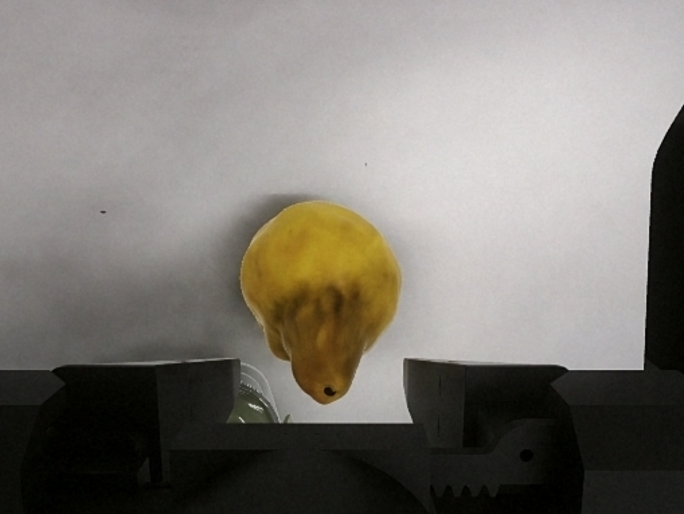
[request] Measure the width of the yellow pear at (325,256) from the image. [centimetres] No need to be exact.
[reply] 7 centimetres
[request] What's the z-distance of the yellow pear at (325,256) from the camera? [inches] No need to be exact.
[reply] 9 inches
